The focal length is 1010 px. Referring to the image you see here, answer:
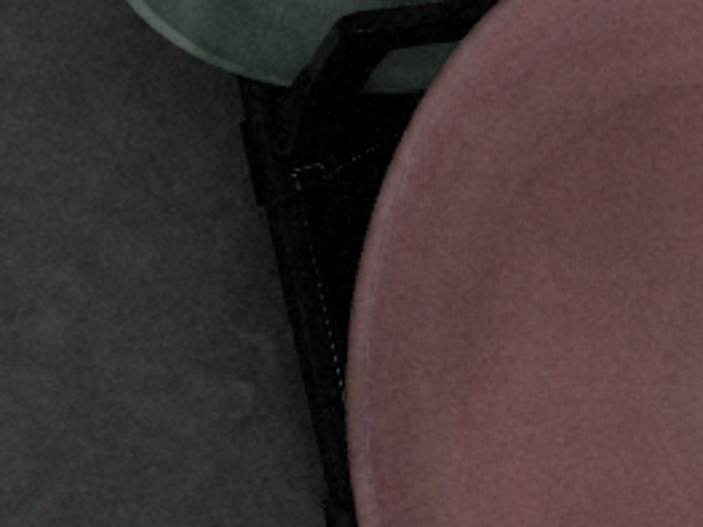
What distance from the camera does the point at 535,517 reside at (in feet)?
0.618

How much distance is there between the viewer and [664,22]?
0.688 feet

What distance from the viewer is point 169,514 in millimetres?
251

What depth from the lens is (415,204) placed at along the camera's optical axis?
0.183 metres

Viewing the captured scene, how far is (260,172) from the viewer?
0.259 meters

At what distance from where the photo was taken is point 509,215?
0.197m

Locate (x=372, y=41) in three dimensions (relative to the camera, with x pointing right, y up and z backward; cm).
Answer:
(0.5, 4.3, -19.8)

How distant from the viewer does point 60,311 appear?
24.7 cm

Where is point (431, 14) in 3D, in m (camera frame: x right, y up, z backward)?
(0.016, 0.047, -0.195)

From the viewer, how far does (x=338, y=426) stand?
0.247 metres

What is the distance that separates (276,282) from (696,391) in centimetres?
10.9

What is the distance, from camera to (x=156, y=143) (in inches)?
10.05

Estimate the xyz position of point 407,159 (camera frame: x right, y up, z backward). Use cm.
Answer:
(0.9, 1.7, -16.5)
